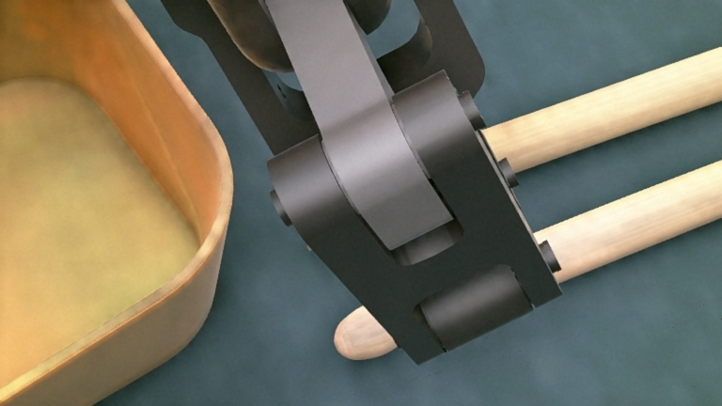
Measure how far the wooden drumstick @ (592, 114) and the point at (499, 217) are from each other. (Unit: centimeters) Use a full sentence.
Answer:
The point at (499, 217) lies at a distance from the wooden drumstick @ (592, 114) of about 23.3cm.
Any idea how far the point at (393, 98) is from the point at (589, 53) (centimeters)? Use a full sentence.
Answer:
The vector from the point at (393, 98) to the point at (589, 53) has a length of 27.8cm.
camera to the wooden drumstick @ (592, 114) distance pls
(Unit: centimeters) Use a full sentence.
Answer:
The wooden drumstick @ (592, 114) appears at a camera distance of 41.1cm.
Need depth of the point at (592, 152) from the camera. (Unit: centimeters) Use a full sentence.
Answer:
The estimated depth of the point at (592, 152) from the camera is 42.3cm.
How far from the camera would you say the point at (499, 217) is (centimeters)? Use a full sentence.
Answer:
Along the camera's viewing axis, the point at (499, 217) is 18.4cm out.
Range to the point at (393, 98) (centimeters)? Use a full sentence.
Answer:
Relative to the camera, the point at (393, 98) sits at a depth of 17.1cm.
